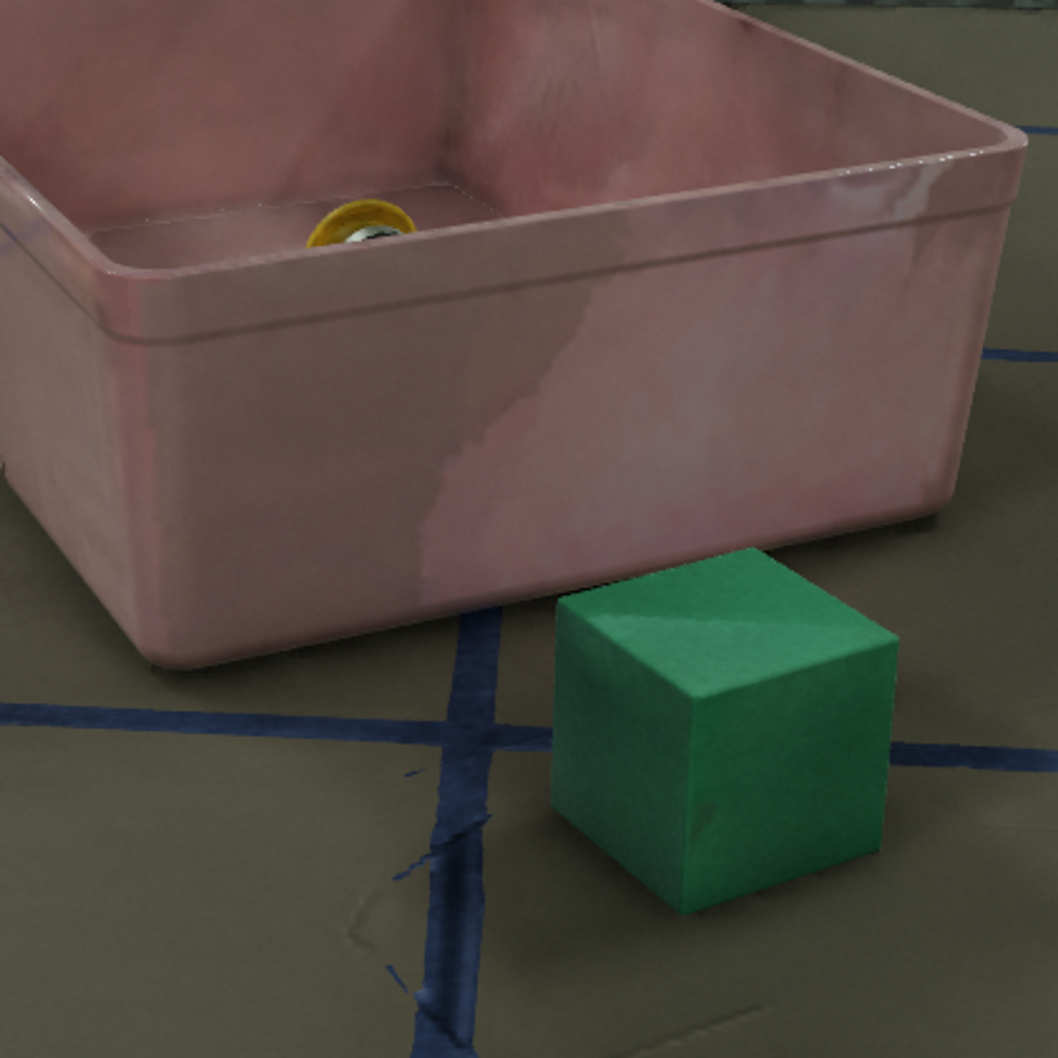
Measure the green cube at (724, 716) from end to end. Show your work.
Actual size ≈ 7.5 cm
Opposite edges: (719, 904), (729, 552)
Size in the image = √((729 - 719)² + (904 - 552)²) = 352 px
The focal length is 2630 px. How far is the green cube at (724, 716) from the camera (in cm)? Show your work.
Depth = focal length × actual size / size in the image = 2630 × 7.5 / 352 = 56.0 cm
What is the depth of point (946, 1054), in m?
0.48
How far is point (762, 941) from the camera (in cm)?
50.9
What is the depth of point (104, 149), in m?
0.88
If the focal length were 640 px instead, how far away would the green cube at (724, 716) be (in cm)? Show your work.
Depth = focal length × actual size / size in the image = 640 × 7.5 / 352 = 13.6 cm
